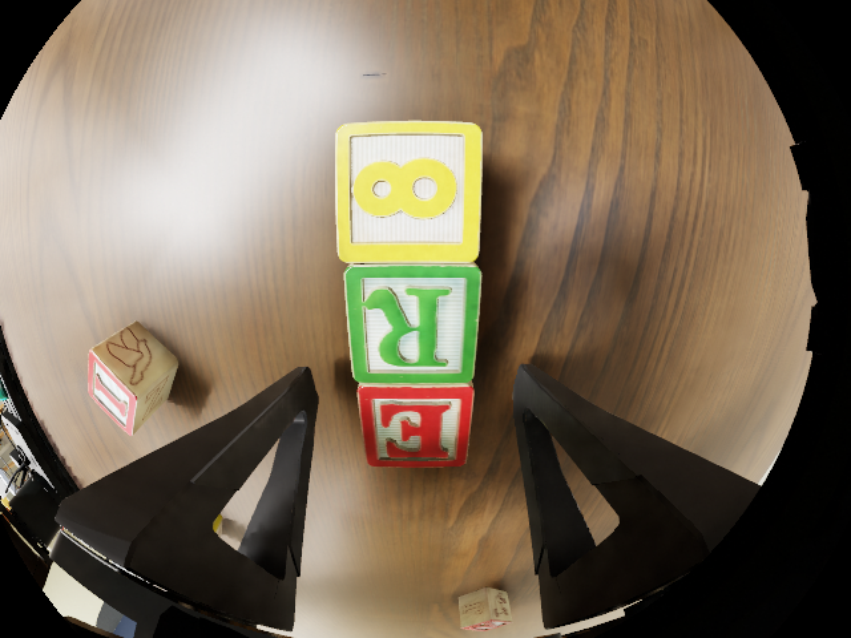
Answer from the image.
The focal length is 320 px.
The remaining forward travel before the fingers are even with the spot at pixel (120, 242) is 2.3 centimeters.
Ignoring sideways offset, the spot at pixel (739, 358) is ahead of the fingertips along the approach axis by 0.7 centimeters.
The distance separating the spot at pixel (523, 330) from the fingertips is 4.0 centimeters.
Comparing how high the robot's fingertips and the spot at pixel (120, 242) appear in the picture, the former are lower.
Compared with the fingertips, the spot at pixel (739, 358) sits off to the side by 17.5 centimeters to the right.
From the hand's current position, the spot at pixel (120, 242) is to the left.
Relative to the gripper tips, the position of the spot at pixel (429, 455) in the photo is lower.
